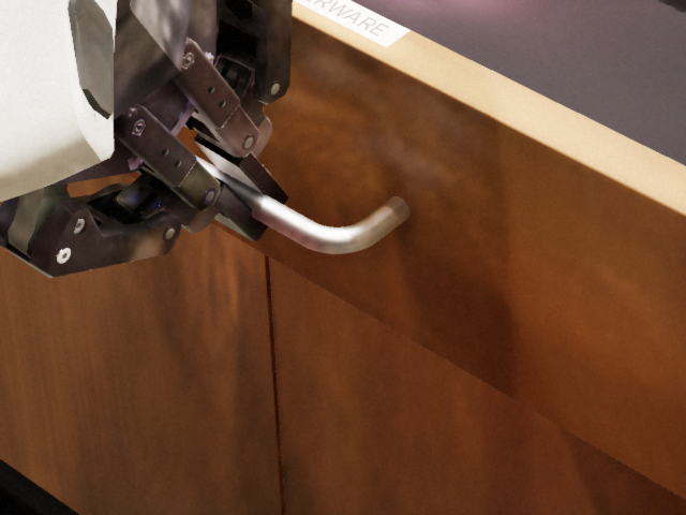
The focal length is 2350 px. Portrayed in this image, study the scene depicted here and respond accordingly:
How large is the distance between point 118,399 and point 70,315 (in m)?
0.063

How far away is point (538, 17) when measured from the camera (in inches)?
35.15

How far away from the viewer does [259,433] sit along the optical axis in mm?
1408

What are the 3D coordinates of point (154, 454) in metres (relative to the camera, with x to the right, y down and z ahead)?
(-0.121, 0.127, 1.515)

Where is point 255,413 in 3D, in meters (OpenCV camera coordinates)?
(-0.052, 0.093, 1.399)

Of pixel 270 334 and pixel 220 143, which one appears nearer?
pixel 220 143

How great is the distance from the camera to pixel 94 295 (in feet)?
4.787

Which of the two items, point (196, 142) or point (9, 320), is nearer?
point (196, 142)

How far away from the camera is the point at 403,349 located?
1255 mm

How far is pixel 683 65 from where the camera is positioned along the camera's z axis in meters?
0.867

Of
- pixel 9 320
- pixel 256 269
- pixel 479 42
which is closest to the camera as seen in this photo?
pixel 479 42

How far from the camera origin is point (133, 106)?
705 mm

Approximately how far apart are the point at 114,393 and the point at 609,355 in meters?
0.797

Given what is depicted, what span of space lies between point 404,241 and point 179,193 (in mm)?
88

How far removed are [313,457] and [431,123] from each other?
651 mm

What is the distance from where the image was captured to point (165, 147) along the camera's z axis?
721 millimetres

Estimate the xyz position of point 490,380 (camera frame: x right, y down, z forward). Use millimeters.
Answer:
(50, 42, 801)

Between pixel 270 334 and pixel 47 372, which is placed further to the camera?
pixel 47 372

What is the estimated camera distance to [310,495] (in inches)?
55.28

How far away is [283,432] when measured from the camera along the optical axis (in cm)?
138.7

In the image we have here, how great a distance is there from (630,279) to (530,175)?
0.147 feet

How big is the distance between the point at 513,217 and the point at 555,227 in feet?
0.056

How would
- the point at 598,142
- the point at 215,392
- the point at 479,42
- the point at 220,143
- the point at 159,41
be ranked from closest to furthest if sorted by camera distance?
1. the point at 159,41
2. the point at 598,142
3. the point at 220,143
4. the point at 479,42
5. the point at 215,392
